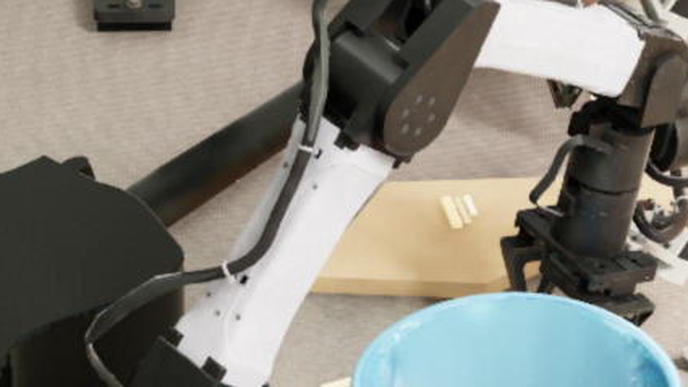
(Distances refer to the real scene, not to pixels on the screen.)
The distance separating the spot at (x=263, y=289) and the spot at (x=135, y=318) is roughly 0.8 feet.
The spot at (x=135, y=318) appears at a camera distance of 11.2 feet.
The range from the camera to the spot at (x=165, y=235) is 11.4 feet.
